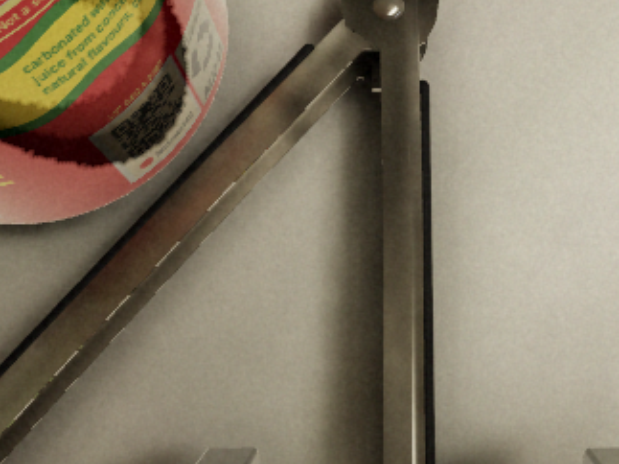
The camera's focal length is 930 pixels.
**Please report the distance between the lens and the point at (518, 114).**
Roughly 16.4 centimeters from the viewpoint.

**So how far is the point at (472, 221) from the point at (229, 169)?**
My estimate is 4.3 centimeters.

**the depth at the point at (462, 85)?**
It's 16.6 centimeters away.

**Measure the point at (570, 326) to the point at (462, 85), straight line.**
Straight line: 4.7 centimeters.

